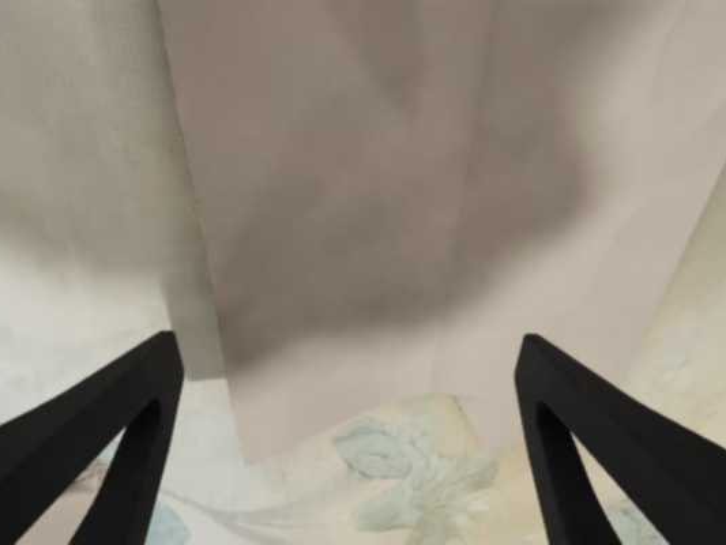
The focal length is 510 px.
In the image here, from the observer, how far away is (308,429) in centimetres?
16.1

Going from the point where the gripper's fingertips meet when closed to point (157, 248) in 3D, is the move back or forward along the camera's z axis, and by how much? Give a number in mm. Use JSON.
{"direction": "forward", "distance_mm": 25}

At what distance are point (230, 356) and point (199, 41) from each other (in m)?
0.076

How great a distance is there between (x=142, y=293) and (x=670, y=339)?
0.179 m

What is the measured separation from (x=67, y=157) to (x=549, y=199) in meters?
0.125

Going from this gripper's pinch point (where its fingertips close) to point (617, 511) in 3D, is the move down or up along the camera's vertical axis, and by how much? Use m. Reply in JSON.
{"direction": "down", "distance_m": 0.097}

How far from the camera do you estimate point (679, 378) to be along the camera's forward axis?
7.69 inches

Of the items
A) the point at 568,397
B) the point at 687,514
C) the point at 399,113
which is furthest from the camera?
the point at 399,113

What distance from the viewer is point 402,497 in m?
0.225

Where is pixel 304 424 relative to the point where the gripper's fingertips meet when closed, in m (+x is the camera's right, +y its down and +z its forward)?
(-0.015, 0.029, 0.041)

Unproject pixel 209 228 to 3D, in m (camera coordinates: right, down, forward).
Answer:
(-0.033, -0.010, 0.110)

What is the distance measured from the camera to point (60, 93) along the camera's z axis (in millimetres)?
118

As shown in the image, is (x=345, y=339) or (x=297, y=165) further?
(x=345, y=339)

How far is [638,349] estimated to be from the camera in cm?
18.4

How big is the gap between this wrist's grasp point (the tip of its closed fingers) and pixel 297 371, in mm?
33

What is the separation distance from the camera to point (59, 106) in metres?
0.119

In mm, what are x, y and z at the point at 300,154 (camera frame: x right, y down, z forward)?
(-13, -25, 110)

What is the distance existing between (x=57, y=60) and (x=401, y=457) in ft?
0.577

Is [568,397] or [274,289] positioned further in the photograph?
[274,289]

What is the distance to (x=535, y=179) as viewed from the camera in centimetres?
13.5

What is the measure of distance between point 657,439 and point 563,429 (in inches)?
1.37

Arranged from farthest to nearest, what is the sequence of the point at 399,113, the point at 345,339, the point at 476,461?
1. the point at 476,461
2. the point at 345,339
3. the point at 399,113

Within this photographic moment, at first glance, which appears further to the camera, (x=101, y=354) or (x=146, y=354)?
(x=101, y=354)

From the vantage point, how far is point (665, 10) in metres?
0.116

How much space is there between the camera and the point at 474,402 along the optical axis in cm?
18.8

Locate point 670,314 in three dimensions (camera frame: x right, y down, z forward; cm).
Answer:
(10.5, 1.4, 17.6)
